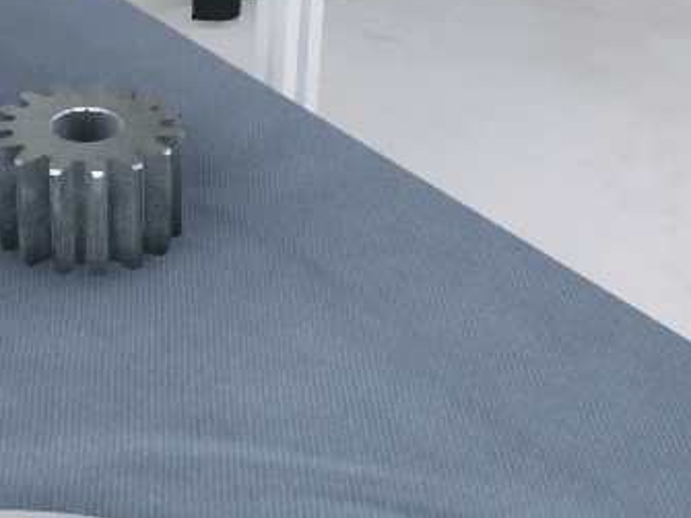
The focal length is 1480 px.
Operator: What is the distance between the camera and point <683, 327>? Report lengths in meters. Answer in JSON.
Robot: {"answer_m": 1.940}
Operator: What is the distance between the camera and point <77, 273>? Report lengths in meters. Answer in JSON.
Robot: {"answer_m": 0.311}
Operator: What is the distance between the camera and the metal gear near <102, 162>? Report lengths in meters. Answer in JSON.
Robot: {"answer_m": 0.300}
